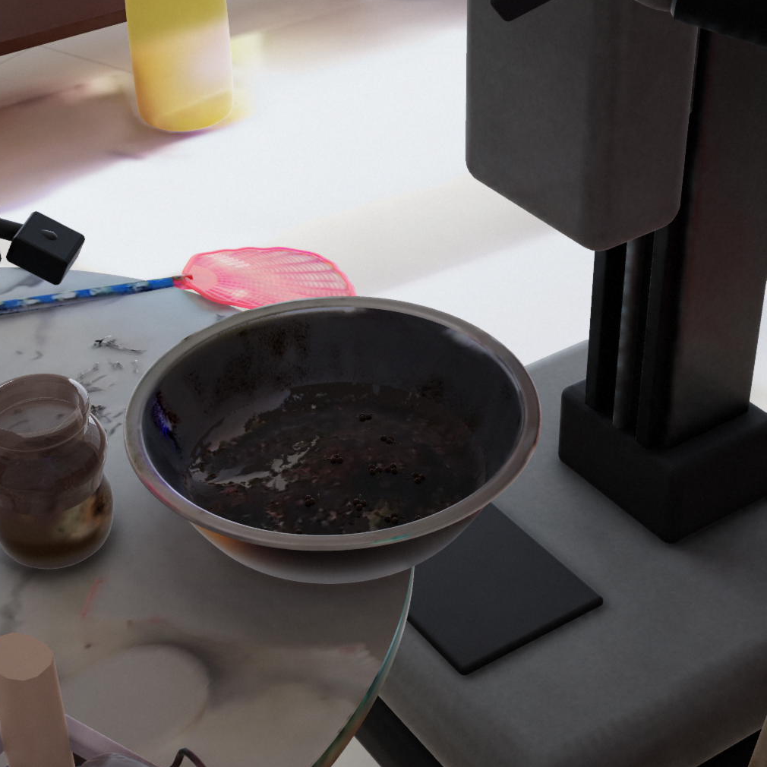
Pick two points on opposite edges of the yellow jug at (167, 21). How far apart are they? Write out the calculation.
Real size ≈ 15.8 cm
Edge pixels: (127, 26), (227, 16)
Size in pixels = sqrt((227 - 127)^2 + (26 - 16)^2) = 100 px
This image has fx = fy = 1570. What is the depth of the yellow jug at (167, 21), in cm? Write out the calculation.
Depth = focal length * real size / size in pixels = 1570 * 15.8 / 100 = 248.1 cm
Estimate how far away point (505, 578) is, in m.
1.356
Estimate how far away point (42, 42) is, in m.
2.706
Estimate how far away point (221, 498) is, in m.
1.066
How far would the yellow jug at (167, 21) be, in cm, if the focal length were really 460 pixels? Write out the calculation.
Depth = focal length * real size / size in pixels = 460 * 15.8 / 100 = 72.7 cm
